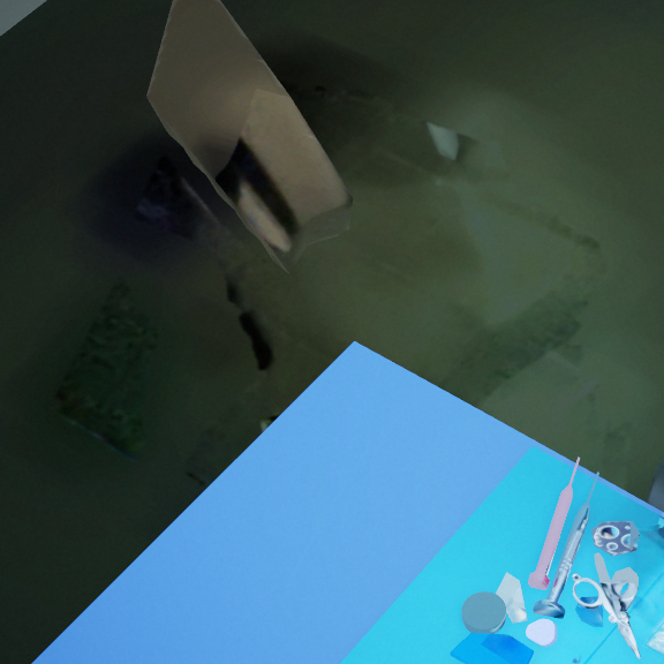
Query: I'm about to grab the round grey container. How wide is it? Give it in metres. Answer in JSON.
Result: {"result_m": 0.03}
Query: Give me the direct distance from the silver scissors at pixel (604,595) to the round grey container at pixel (481,617). Give it in metres. Answer in JSON.
Result: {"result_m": 0.10}
